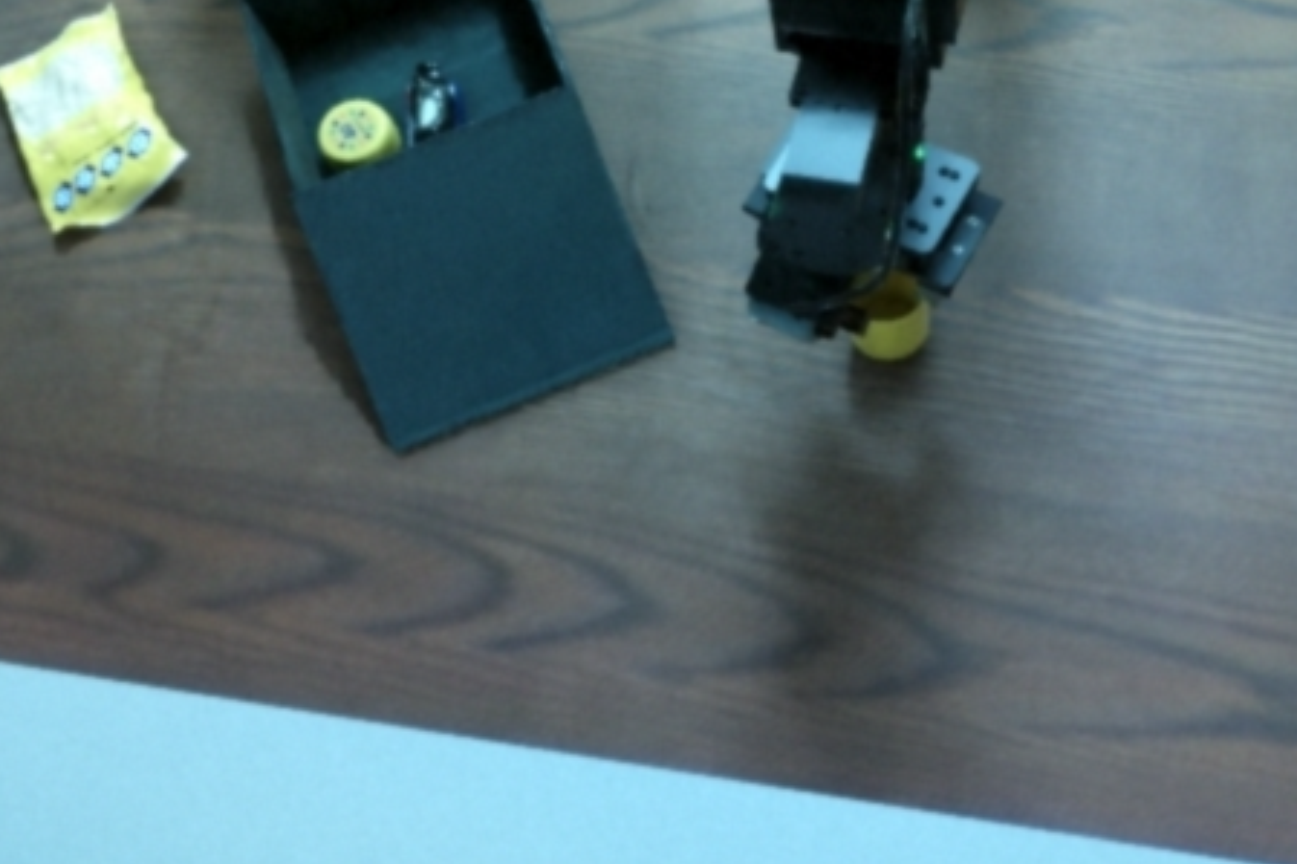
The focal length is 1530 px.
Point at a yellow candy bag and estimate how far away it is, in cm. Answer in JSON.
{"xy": [76, 157], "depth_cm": 111.9}
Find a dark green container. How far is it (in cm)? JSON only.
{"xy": [501, 293], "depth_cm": 101.3}
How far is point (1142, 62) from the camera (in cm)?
105.9
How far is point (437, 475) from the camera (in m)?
1.00
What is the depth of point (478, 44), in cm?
113.6
